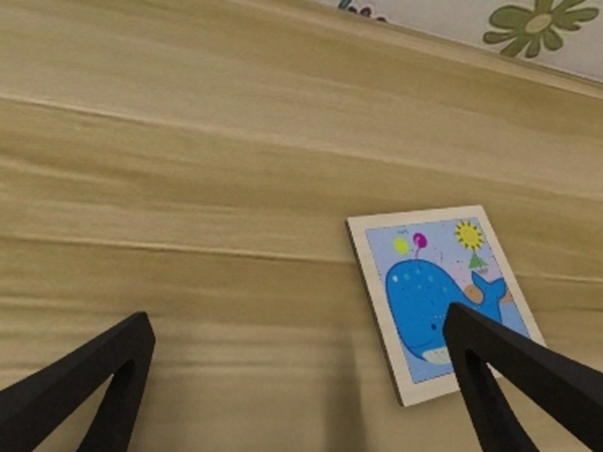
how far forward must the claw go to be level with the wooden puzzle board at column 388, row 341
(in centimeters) Close to 4.4 centimeters.
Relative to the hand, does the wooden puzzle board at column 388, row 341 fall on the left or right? Looks like right.
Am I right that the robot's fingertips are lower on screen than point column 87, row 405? No.
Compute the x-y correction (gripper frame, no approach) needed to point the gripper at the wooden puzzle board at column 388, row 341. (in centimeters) Shift 5.1 centimeters right and 6.0 centimeters down.
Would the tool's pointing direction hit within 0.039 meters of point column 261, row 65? No
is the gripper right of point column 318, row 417 No
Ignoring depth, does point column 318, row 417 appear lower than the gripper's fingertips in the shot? Yes.
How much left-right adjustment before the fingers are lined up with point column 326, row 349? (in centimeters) Roughly 1.7 centimeters right.
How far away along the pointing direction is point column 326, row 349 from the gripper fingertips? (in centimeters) I'd say 3.9 centimeters.
